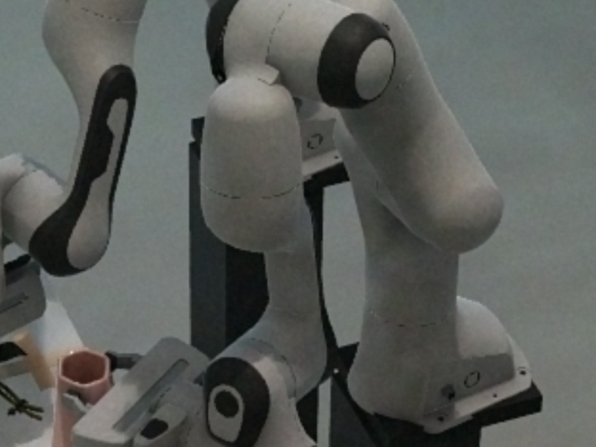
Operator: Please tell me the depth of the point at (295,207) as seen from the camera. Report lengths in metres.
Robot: about 3.40 m
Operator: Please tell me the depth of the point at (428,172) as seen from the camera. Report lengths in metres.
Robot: about 3.57 m
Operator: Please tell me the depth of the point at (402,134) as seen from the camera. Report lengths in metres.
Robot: about 3.54 m
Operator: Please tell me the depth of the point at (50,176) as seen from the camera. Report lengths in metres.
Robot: about 3.72 m
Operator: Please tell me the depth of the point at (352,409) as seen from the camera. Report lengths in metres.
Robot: about 3.88 m
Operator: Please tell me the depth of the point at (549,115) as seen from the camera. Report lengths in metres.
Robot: about 5.61 m
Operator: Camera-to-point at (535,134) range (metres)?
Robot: about 5.56 m
